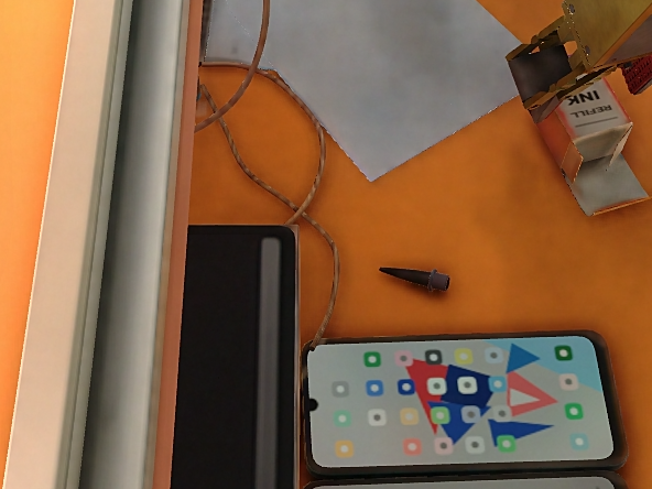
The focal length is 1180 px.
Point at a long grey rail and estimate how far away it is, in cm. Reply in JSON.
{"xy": [83, 165], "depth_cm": 35.5}
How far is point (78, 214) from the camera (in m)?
0.34
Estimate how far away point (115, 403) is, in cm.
33.1
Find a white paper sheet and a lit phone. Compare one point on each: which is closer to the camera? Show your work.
White paper sheet: at (382, 88), depth ~ 77.3 cm
Lit phone: at (402, 424), depth ~ 64.0 cm
Comparison: 64.0 < 77.3
Answer: lit phone
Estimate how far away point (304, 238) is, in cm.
71.8
